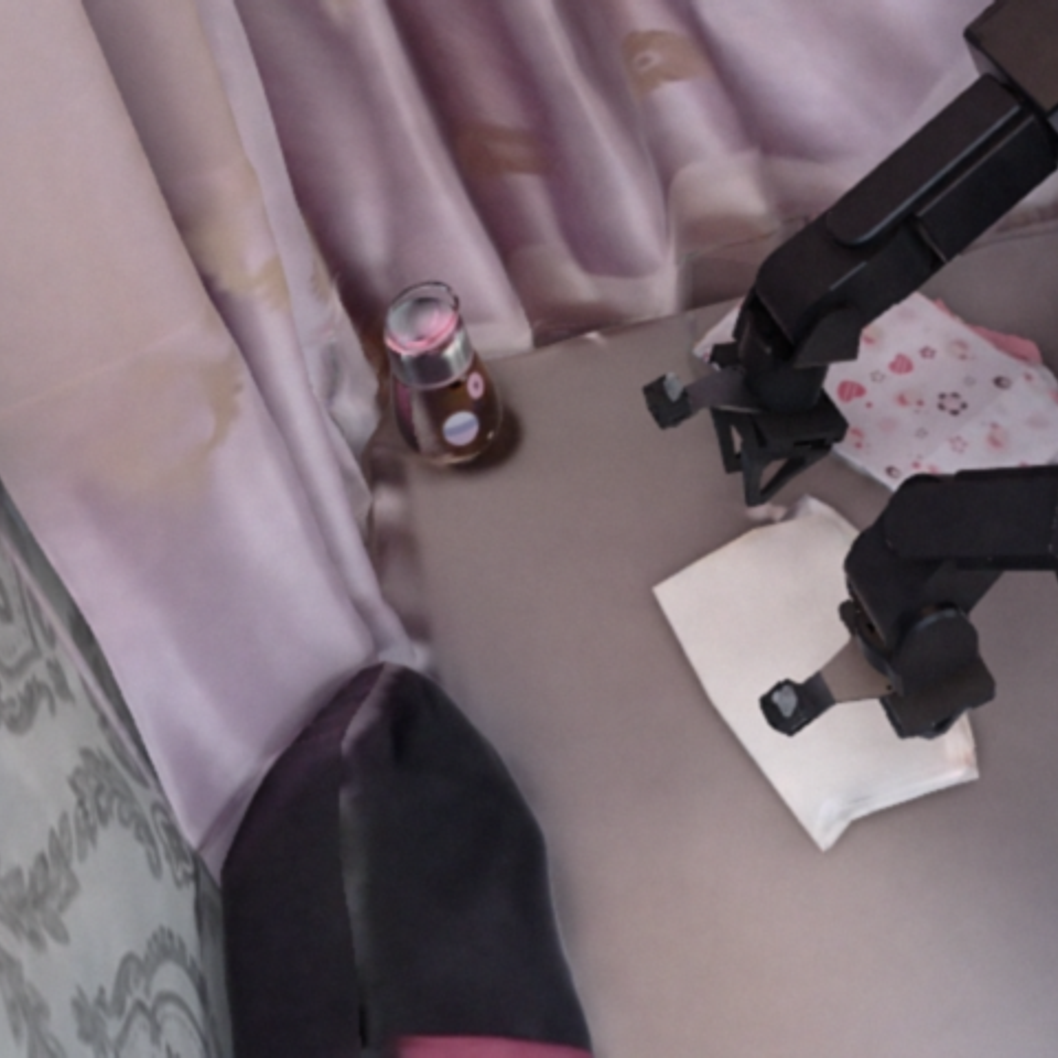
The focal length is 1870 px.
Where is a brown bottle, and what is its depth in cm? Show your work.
Position in the image: (477, 406)
Edges: (396, 424), (497, 394)
Size in pixels = √((497 - 396)² + (424 - 394)²) = 105 px
Physical size ≈ 8.3 cm
Depth = focal length × physical size / size in pixels = 1870 × 8.3 / 105 = 147.8 cm
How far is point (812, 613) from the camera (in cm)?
137.4
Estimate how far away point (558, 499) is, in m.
1.471
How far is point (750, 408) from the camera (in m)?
1.292
